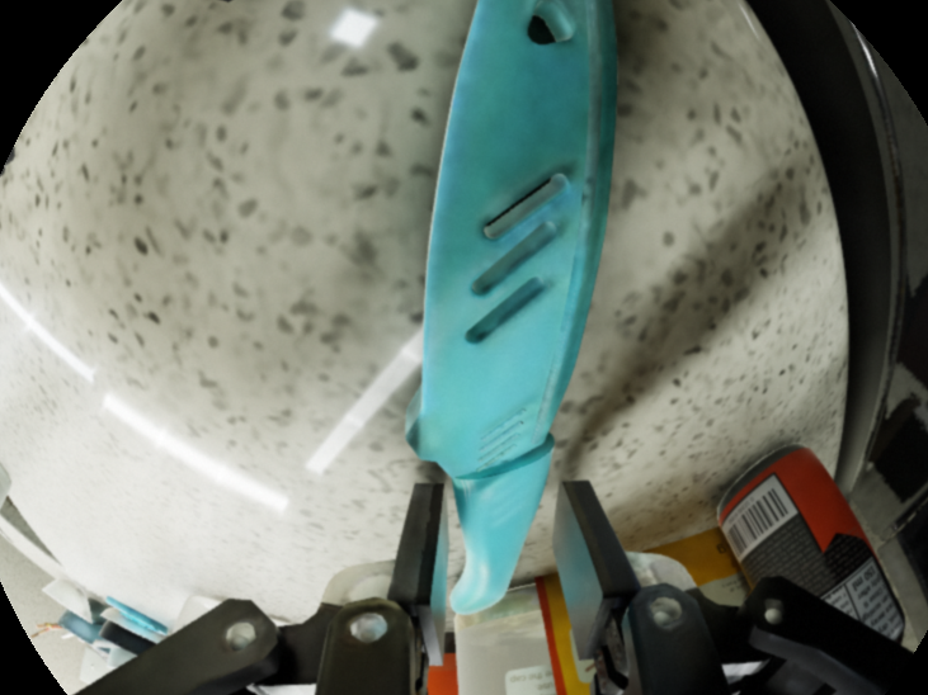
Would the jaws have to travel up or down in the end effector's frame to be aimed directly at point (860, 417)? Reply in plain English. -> Move up.
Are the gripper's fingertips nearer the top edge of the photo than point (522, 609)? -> Yes.
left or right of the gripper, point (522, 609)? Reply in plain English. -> right
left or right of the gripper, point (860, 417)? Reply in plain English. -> right
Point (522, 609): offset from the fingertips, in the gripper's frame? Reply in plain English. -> It's 1.3 cm right, 7.2 cm down and 2.5 cm forward in the gripper's frame.
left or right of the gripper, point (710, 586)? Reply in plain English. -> right
